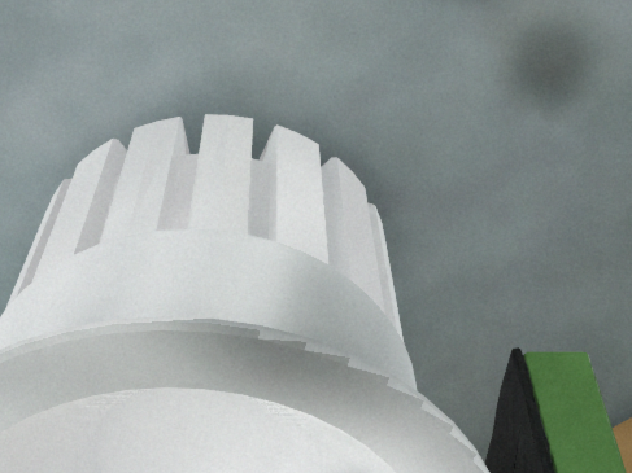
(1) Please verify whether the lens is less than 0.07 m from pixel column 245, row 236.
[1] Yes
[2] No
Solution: [2]
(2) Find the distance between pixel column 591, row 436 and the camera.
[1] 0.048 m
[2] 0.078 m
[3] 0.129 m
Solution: [3]
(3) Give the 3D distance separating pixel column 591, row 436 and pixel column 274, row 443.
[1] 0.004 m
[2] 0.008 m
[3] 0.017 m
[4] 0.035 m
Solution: [4]
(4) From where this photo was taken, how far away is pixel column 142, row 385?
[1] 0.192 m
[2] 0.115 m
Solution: [2]
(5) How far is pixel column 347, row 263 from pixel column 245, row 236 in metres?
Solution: 0.014 m.
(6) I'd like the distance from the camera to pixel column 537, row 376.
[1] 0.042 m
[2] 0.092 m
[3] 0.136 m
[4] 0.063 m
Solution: [3]
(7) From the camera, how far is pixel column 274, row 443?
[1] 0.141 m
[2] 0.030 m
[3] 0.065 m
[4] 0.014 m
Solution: [1]
